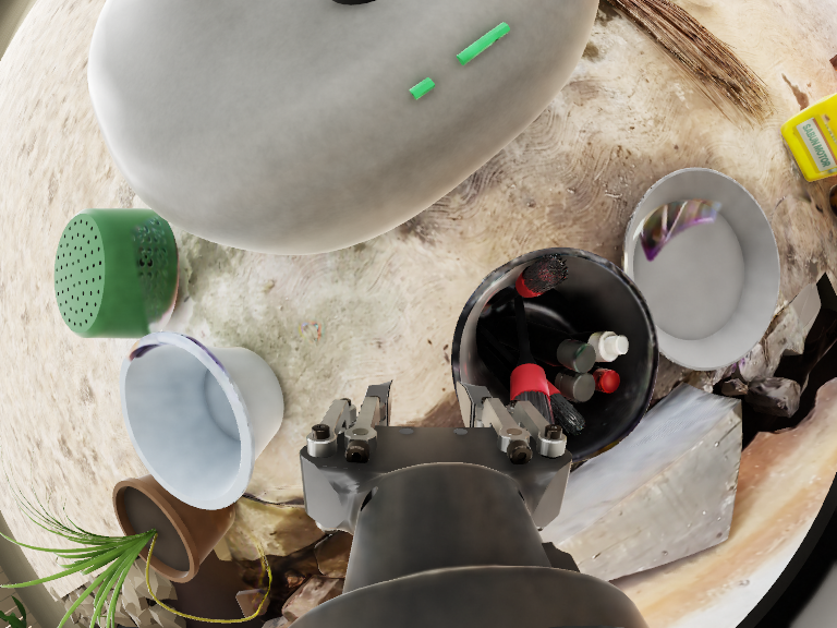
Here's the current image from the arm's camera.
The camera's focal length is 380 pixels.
Which is nearer to the fingers' tips: the pale blue tub @ (174, 381) or the small brush @ (535, 285)?
1. the pale blue tub
2. the small brush
2
Move the end effector until it points at the light grey basin @ (686, 230) — how far in each direction, sideways and vertical?
1. 338 millimeters to the left, 128 millimeters up
2. 338 millimeters to the left, 128 millimeters down
3. 338 millimeters to the right, 128 millimeters up
4. 338 millimeters to the right, 128 millimeters down
3
Give the vertical distance between the gripper's pointing direction and the spot at (519, 159) in the hand-mounted camera view.
1. 205 millimeters down
2. 205 millimeters up
2
